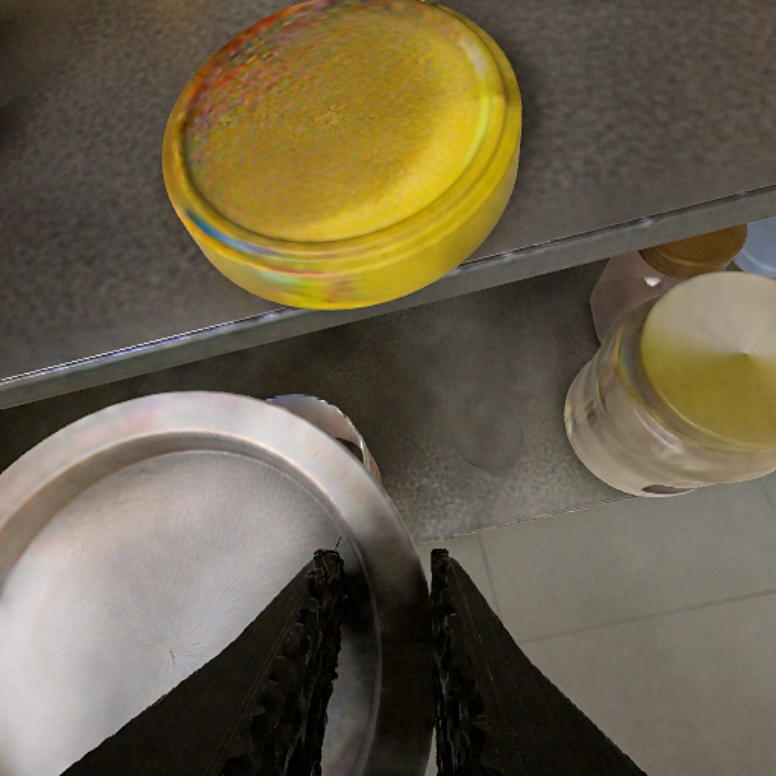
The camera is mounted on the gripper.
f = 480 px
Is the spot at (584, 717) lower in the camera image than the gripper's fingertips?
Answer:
yes
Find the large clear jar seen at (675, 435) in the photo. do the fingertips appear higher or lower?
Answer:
lower
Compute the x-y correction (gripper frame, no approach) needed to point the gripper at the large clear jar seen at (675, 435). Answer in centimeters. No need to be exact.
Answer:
16 centimetres right and 7 centimetres down
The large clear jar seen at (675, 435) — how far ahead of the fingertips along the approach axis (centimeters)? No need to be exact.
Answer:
18 centimetres
